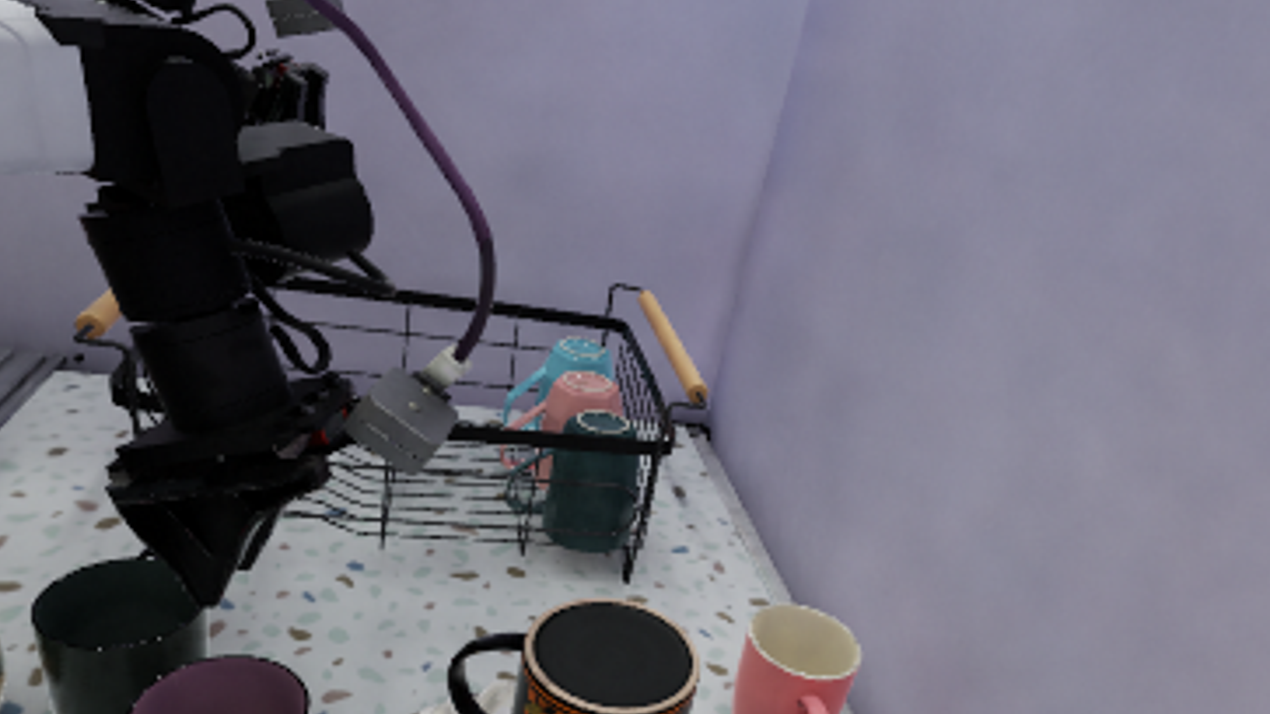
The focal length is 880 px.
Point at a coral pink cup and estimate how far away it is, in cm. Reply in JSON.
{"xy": [792, 698], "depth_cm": 59.4}
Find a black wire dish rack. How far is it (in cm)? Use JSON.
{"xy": [659, 323], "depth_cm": 87.0}
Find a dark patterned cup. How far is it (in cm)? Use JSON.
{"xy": [596, 684], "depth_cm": 47.8}
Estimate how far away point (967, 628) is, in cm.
60.4
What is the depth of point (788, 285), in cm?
95.0
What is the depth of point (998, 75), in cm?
62.0
